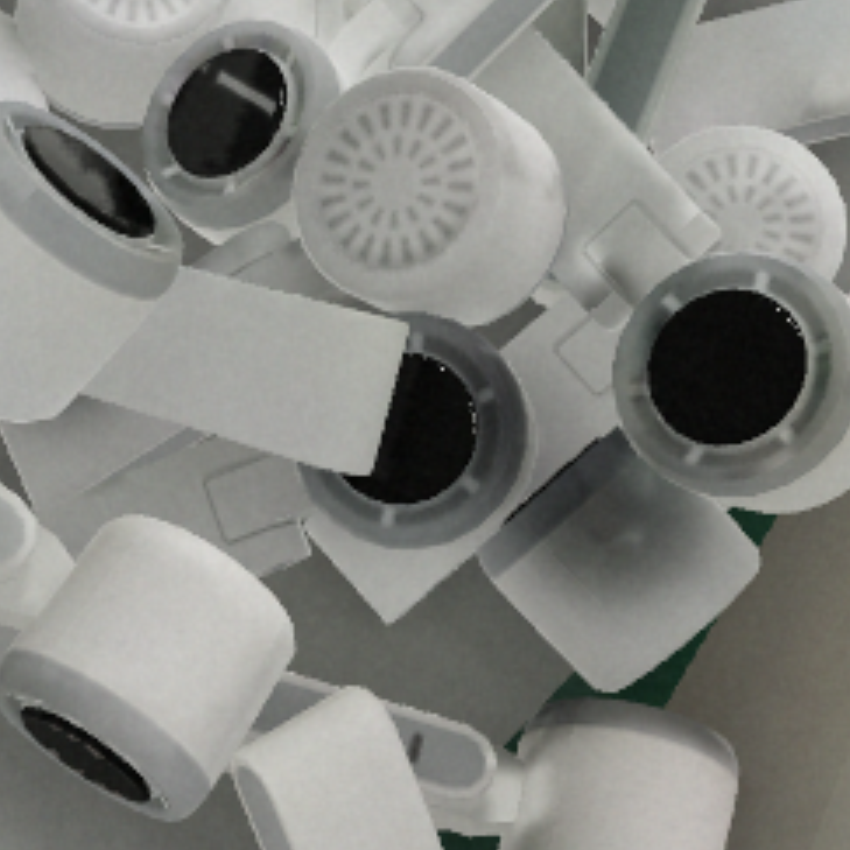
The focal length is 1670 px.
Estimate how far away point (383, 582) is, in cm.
45.6
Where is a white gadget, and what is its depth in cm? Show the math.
Location: (379, 194)
Endpoints: (367, 299), (425, 66)
Apparent span = √((425 − 367)² + (299 − 66)²) = 240 px
Physical span ≈ 5.6 cm
Depth = focal length × physical span ÷ apparent span = 1670 × 5.6 ÷ 240 = 39.0 cm
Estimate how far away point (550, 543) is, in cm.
42.5
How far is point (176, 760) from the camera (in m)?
0.374
